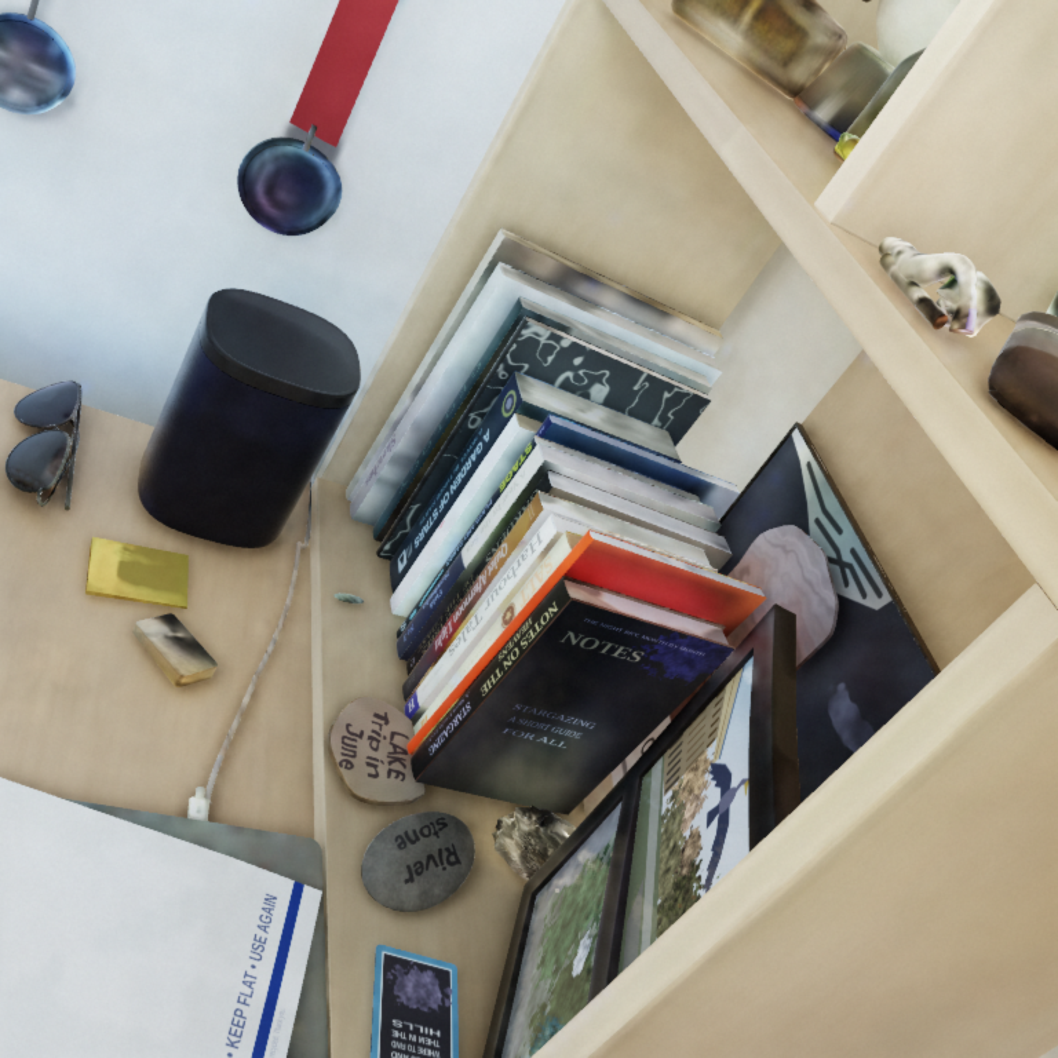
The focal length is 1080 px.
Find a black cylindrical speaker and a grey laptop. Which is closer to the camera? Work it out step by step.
Black cylindrical speaker: pixel (281, 419), depth ≈ 77.3 cm
Grey laptop: pixel (255, 849), depth ≈ 64.0 cm
Compare the depths: 64.0 < 77.3
Closer: grey laptop
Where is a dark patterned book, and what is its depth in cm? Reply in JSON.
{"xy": [668, 409], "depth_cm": 84.4}
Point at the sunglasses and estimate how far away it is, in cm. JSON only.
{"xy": [32, 455], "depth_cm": 78.6}
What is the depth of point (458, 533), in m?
0.811
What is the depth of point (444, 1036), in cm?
61.0
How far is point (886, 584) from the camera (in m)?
0.616
